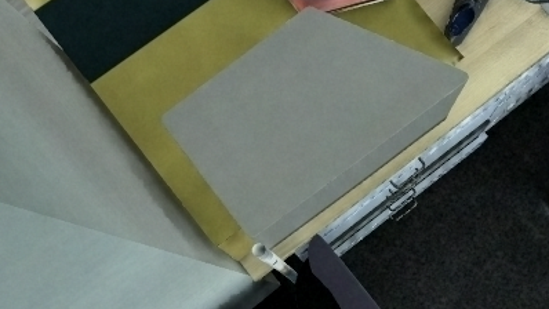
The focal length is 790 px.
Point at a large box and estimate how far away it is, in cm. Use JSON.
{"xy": [338, 113], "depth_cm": 144.4}
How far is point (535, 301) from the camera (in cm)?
287.3
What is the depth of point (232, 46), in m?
1.755
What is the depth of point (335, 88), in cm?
145.3
